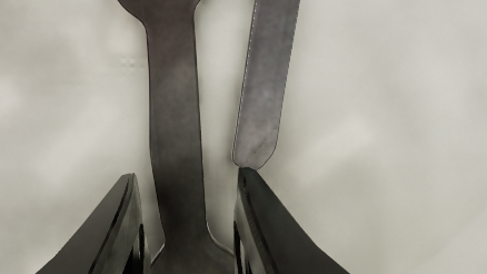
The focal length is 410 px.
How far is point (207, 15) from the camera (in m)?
0.12
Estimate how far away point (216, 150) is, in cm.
12.4
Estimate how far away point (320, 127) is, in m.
0.12
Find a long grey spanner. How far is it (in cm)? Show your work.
Position in the image: (281, 0)
Endpoints: (252, 12), (296, 20)
Size in pixels = sqrt((296 - 252)**2 + (20 - 12)**2) = 45 px
Real size ~ 1.3 cm
Distance = focal length * real size / size in pixels = 410 * 1.3 / 45 = 11.8 cm
